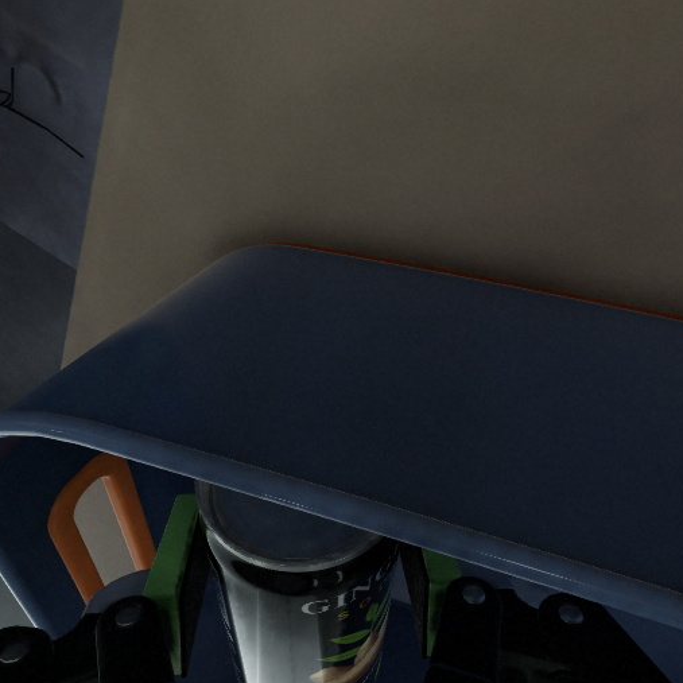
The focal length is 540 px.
Find the distance between pixel x=402, y=329 and the camera. [cm] 11.7cm
Depth check: which is nearer the camera, pixel x=112, y=210 or pixel x=507, y=193? pixel x=507, y=193
How do pixel x=369, y=73 and pixel x=28, y=93 compare, which is closer to the camera? pixel x=369, y=73
Based on this photo, what's the distance between pixel x=402, y=329 and pixel x=222, y=311, in cm? 4.0cm
How far is pixel x=570, y=275 from where the picture was taken, in cm? 13.6cm
How far is pixel x=222, y=311 from me, looking through this camera, in cm? 12.0cm
